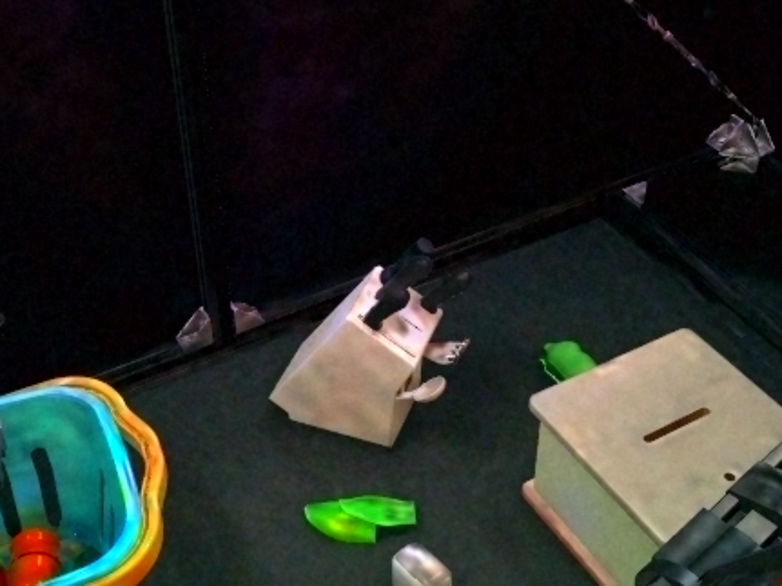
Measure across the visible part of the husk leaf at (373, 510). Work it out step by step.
Physical span ≈ 5.5 cm
Edges: (343, 510), (415, 510)
Span in pixels = 415 - 343 = 72 px
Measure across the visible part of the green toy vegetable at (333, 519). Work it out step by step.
Physical span ≈ 6.1 cm
Edges: (306, 504), (375, 543)
Span in pixels = √((375 - 306)² + (543 - 504)²) = 79 px
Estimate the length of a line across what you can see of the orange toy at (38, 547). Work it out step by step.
Physical span ≈ 3.7 cm
Edges: (9, 545), (59, 549)
Span in pixels = √((59 - 9)² + (549 - 545)²) = 50 px
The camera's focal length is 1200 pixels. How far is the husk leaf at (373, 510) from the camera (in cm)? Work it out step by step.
Depth = focal length × physical span / span in pixels = 1200 × 5.5 / 72 = 91.7 cm
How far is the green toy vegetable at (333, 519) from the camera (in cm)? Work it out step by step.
Depth = focal length × physical span / span in pixels = 1200 × 6.1 / 79 = 92.7 cm
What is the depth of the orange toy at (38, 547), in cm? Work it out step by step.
Depth = focal length × physical span / span in pixels = 1200 × 3.7 / 50 = 88.8 cm
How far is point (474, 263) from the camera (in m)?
1.157
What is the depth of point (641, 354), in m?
0.898
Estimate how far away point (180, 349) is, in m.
1.058
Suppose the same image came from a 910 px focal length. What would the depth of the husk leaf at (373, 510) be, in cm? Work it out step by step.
Depth = focal length × physical span / span in pixels = 910 × 5.5 / 72 = 69.5 cm
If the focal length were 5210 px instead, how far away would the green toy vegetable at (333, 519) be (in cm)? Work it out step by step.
Depth = focal length × physical span / span in pixels = 5210 × 6.1 / 79 = 402.3 cm
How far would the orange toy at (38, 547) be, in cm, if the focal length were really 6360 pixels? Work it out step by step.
Depth = focal length × physical span / span in pixels = 6360 × 3.7 / 50 = 470.6 cm
